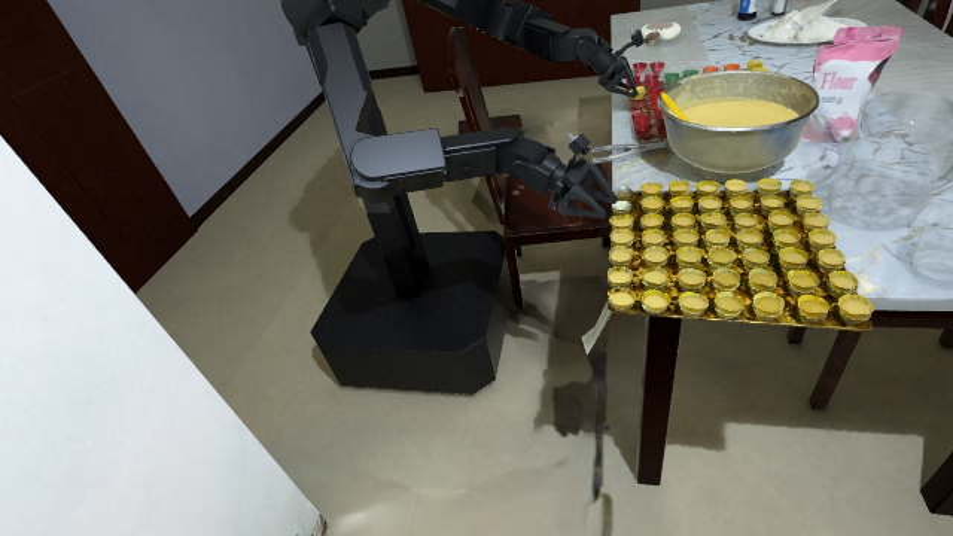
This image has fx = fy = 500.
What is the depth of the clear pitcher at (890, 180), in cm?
78.7
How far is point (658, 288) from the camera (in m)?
0.785
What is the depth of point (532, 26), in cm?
127.0
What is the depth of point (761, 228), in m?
0.868
